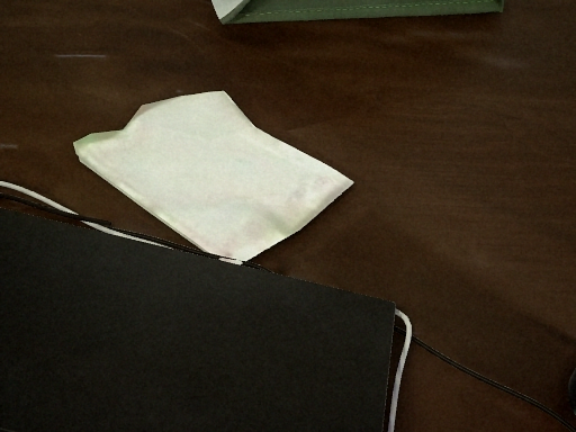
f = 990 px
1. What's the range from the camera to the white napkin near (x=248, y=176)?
76.3 cm
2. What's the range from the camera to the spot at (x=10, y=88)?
81.6 cm
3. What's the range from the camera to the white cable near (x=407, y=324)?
66.8 cm
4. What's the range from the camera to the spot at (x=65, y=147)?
77.1 cm
